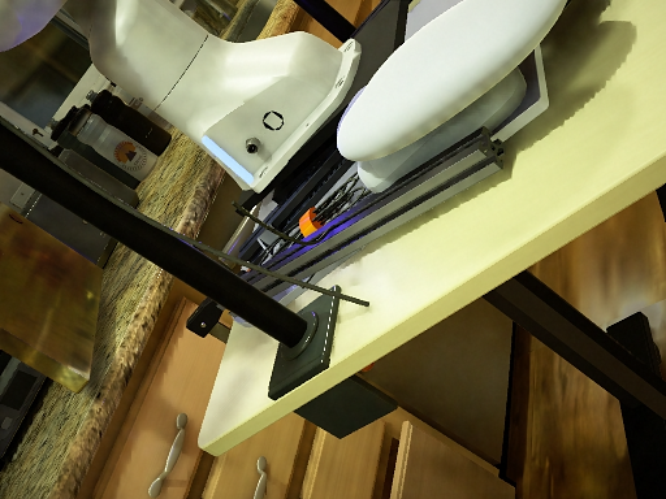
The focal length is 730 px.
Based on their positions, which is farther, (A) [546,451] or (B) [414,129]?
(A) [546,451]

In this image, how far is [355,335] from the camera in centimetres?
60.9

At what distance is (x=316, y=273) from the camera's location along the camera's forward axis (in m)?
0.727

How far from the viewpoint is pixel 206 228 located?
123.8cm

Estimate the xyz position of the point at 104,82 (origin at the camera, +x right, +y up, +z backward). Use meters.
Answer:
(-0.654, 0.479, -2.104)

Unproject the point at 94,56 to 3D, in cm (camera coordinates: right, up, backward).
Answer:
(-26.0, 21.0, -79.9)

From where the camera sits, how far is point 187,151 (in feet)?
5.035

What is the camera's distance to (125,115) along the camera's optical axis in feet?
5.871

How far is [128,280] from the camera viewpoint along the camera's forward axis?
1.257 metres

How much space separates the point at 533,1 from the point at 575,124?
0.092 metres

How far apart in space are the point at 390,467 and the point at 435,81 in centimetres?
99.1

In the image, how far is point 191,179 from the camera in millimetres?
1312

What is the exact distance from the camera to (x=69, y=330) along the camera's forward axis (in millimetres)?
971

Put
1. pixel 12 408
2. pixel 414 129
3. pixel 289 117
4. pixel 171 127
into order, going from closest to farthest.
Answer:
pixel 414 129 → pixel 289 117 → pixel 12 408 → pixel 171 127

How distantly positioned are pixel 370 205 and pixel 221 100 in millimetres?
245

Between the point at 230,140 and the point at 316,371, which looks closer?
the point at 316,371

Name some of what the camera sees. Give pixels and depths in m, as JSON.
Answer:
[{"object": "white squeeze bottle", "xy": [139, 157], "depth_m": 1.783}]

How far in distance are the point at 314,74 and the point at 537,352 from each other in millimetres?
1147
